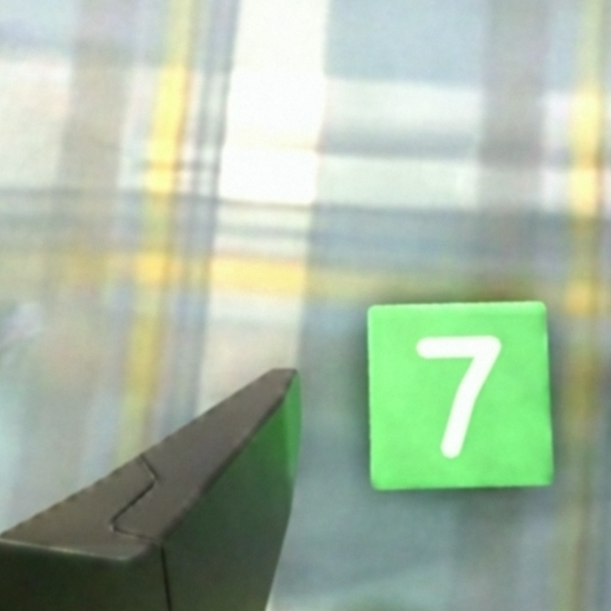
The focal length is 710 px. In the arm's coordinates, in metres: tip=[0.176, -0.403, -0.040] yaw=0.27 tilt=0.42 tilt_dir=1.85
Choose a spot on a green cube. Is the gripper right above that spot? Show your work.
Green cube: pixel (472, 379)
Spot straight below the gripper: (459, 394)
Offset right in the image ~ 0.003 m
Offset up in the image ~ 0.002 m
Image right, in the arm's axes = (cos(yaw), sin(yaw)) = (cos(0.27), sin(0.27)) = (0.964, 0.267)
Image up, in the arm's axes = (-sin(yaw), cos(yaw)) = (-0.267, 0.964)
Move = offset right * image right + offset up * image up = 0.003 * (0.964, 0.267) + 0.002 * (-0.267, 0.964) = (0.002, 0.003) m
Goal = tip + move = (0.176, -0.403) + (0.002, 0.003) = (0.178, -0.400) m
Length of the move = sqrt(0.002**2 + 0.003**2) = 0.004 m
Lined up (within 0.02 m)? 0.004 < 0.02, so yes
